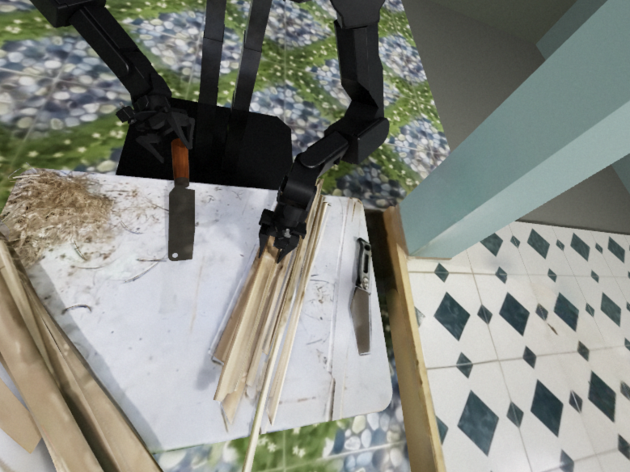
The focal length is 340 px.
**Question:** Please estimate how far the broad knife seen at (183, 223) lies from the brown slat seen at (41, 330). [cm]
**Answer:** 28.2 centimetres.

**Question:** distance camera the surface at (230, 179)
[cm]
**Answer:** 132.1 centimetres.

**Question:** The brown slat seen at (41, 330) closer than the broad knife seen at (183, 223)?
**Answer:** Yes.

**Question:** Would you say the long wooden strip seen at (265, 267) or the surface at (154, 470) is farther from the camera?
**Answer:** The long wooden strip seen at (265, 267).

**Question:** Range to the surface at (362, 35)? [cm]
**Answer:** 64.8 centimetres.

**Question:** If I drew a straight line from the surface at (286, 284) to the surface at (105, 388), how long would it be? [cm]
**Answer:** 35.0 centimetres.

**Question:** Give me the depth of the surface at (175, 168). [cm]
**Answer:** 82.6 centimetres.

